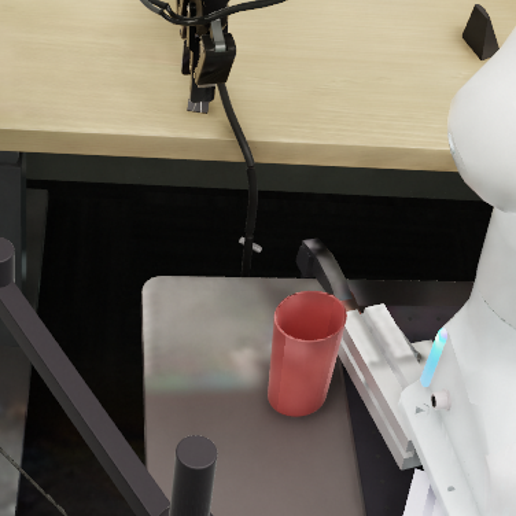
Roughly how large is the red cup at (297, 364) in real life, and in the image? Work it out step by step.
Actual size ≈ 11.0 cm
Opposite edges: (284, 414), (317, 291)
Size in pixels = √((317 − 284)² + (414 − 291)²) = 127 px
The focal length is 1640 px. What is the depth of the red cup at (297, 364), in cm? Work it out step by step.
Depth = focal length × actual size ÷ size in pixels = 1640 × 11.0 ÷ 127 = 142.0 cm
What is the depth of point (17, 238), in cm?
214.5
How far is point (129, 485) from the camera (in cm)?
98.4
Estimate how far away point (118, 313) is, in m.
2.396
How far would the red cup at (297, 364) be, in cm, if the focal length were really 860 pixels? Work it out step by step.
Depth = focal length × actual size ÷ size in pixels = 860 × 11.0 ÷ 127 = 74.5 cm
